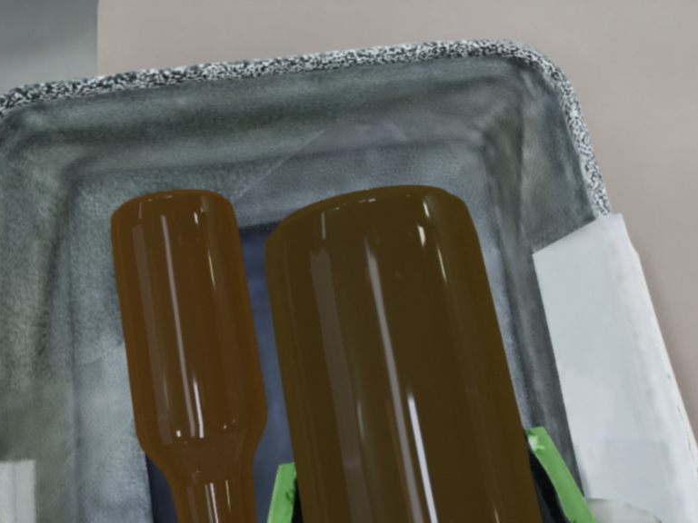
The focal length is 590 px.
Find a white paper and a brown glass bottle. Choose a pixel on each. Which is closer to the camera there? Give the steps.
White paper: pixel (614, 329), depth ≈ 20.4 cm
Brown glass bottle: pixel (365, 366), depth ≈ 11.8 cm
Comparison: 11.8 < 20.4
Answer: brown glass bottle
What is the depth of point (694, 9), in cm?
32.4
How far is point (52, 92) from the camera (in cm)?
20.7
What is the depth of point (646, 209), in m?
0.300
